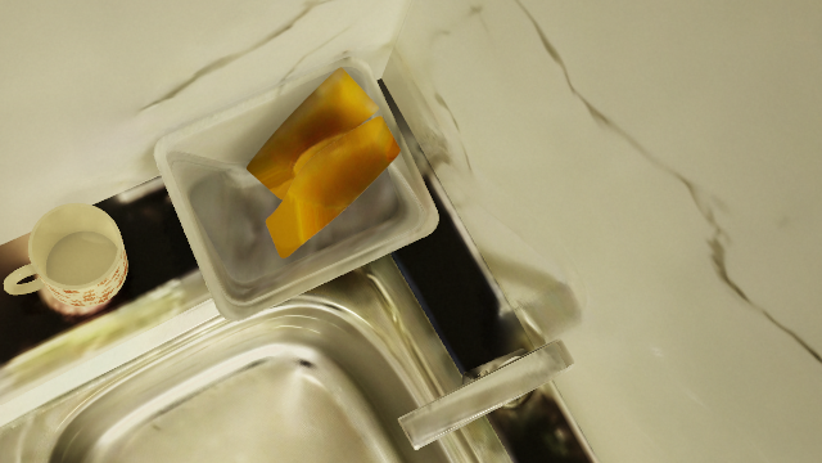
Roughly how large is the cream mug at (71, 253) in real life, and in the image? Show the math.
Actual size ≈ 9.4 cm
Edges: (28, 245), (128, 264)
Size in the image = sqrt((128 - 28)^2 + (264 - 245)^2) = 102 px
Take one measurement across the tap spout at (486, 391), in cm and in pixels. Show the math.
Actual size ≈ 2.7 cm
Edges: (479, 376), (495, 408)
Size in the image = sqrt((495 - 479)^2 + (408 - 376)^2) = 36 px
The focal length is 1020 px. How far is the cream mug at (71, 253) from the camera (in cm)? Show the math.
Distance = focal length * actual size / size in the image = 1020 * 9.4 / 102 = 94.0 cm
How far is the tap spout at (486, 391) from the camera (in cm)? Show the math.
Distance = focal length * actual size / size in the image = 1020 * 2.7 / 36 = 76.5 cm
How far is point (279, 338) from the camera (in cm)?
112.4
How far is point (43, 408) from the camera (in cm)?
94.0
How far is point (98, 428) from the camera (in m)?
1.04
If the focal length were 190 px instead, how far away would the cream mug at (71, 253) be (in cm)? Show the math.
Distance = focal length * actual size / size in the image = 190 * 9.4 / 102 = 17.5 cm
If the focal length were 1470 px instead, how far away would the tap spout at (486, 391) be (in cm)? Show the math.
Distance = focal length * actual size / size in the image = 1470 * 2.7 / 36 = 110.3 cm
